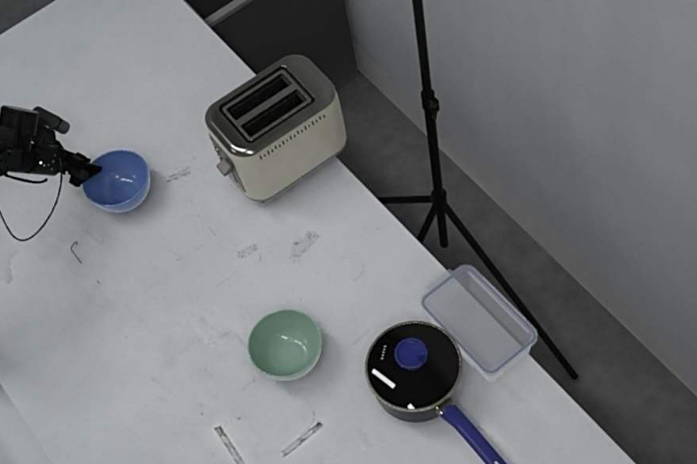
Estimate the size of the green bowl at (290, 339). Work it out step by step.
Physical span: about 13.3 cm
Edge pixels: (268, 377), (301, 311)
Span in the image = sqrt((301 - 268)^2 + (377 - 311)^2) = 74 px
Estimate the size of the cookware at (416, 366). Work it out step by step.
Physical span: about 16.3 cm
Edge pixels: (364, 366), (462, 366)
Span in the image = 462 - 364 = 98 px
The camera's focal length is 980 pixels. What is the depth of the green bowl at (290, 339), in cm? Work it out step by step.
Distance from the camera = focal length * physical span / span in the image = 980 * 13.3 / 74 = 176.1 cm
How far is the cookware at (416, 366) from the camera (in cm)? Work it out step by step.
Distance from the camera = focal length * physical span / span in the image = 980 * 16.3 / 98 = 163.0 cm
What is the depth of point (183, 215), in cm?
189.9
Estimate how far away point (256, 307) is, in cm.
179.4
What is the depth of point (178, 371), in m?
1.752
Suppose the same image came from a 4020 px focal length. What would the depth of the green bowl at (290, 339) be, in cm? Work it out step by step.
Distance from the camera = focal length * physical span / span in the image = 4020 * 13.3 / 74 = 722.5 cm
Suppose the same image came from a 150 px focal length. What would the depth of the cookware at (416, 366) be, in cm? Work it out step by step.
Distance from the camera = focal length * physical span / span in the image = 150 * 16.3 / 98 = 24.9 cm
